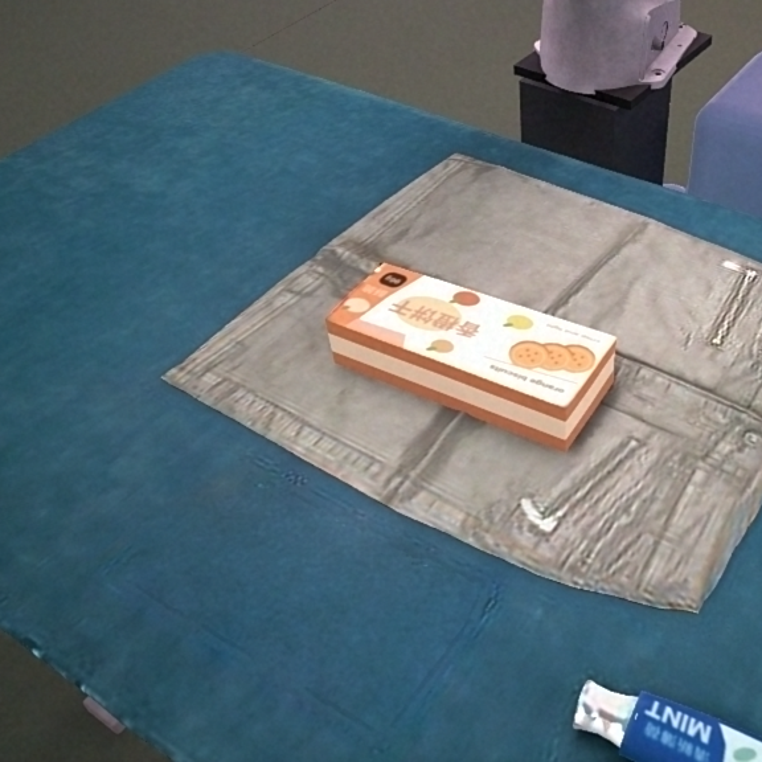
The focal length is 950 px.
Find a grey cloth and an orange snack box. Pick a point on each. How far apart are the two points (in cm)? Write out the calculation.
Grey cloth: pixel (749, 377), depth: about 79.3 cm
Orange snack box: pixel (549, 357), depth: about 74.6 cm
Gap across the image: about 16.9 cm
Depth gap = 79.3 - 74.6 = 4.7 cm
Straight-line distance = sqrt(gap across the image^2 + depth gap^2) = sqrt(16.9^2 + 4.7^2) = 17.5 cm
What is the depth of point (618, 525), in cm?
69.1
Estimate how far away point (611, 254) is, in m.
0.915
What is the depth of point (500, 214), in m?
0.973
